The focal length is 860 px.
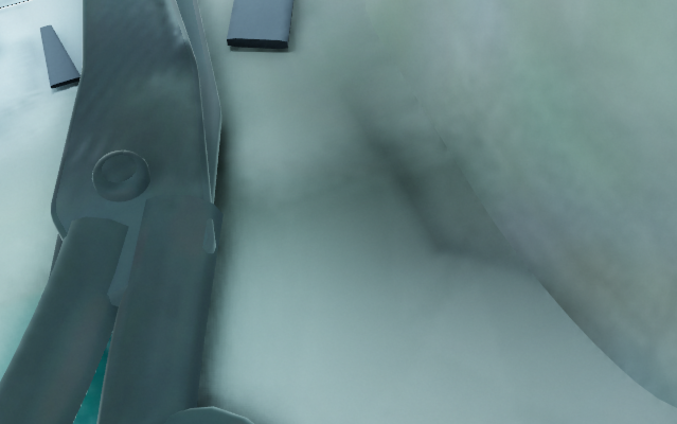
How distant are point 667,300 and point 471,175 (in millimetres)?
45

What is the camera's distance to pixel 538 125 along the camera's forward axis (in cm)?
15.1

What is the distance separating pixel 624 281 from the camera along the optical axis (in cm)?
14.2

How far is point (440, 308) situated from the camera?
5.91 inches

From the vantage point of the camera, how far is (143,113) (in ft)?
0.53

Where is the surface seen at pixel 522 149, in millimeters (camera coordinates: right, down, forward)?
(33, -11, 156)

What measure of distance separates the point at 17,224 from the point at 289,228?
0.05 m

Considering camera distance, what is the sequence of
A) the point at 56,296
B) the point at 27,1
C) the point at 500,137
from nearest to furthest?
the point at 56,296 → the point at 500,137 → the point at 27,1

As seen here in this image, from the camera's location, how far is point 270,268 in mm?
155

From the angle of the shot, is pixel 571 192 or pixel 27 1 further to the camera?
pixel 27 1

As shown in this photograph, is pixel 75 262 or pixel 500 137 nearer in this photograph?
pixel 75 262

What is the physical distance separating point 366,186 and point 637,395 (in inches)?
2.42

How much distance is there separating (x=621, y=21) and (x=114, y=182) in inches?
3.36

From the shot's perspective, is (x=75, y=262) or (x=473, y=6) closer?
(x=75, y=262)

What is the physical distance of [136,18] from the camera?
0.580ft

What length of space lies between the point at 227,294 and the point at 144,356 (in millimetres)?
24

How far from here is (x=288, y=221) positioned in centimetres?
16.1

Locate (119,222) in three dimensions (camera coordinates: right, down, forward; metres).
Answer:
(-0.038, 0.002, 0.147)

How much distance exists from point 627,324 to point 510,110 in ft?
0.14

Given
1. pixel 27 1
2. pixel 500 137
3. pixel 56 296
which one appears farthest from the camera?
pixel 27 1

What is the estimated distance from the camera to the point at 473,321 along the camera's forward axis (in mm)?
149

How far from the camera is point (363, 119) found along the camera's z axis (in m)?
0.17

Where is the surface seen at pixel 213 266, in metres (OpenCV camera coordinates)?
(-0.021, 0.009, 0.146)
